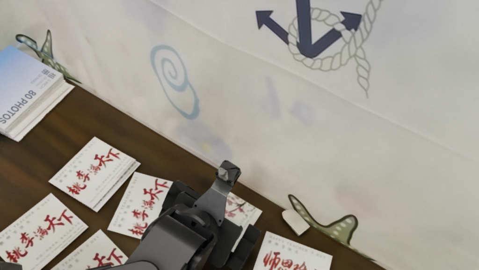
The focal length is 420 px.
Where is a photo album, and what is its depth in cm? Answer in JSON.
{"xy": [56, 94], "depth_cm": 78.8}
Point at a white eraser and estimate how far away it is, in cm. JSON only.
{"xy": [289, 218], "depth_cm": 67.9}
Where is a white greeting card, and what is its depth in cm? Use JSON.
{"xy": [76, 177], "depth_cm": 68.8}
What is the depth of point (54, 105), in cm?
77.7
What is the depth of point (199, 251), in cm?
48.3
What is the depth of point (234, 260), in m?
0.58
